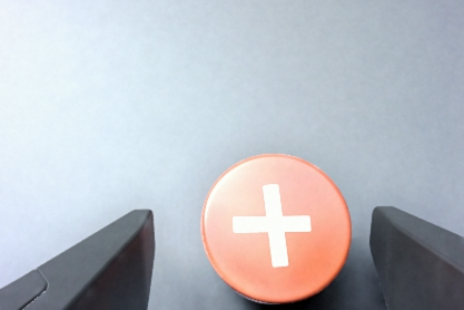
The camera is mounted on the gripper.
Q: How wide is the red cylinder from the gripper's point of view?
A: 28mm
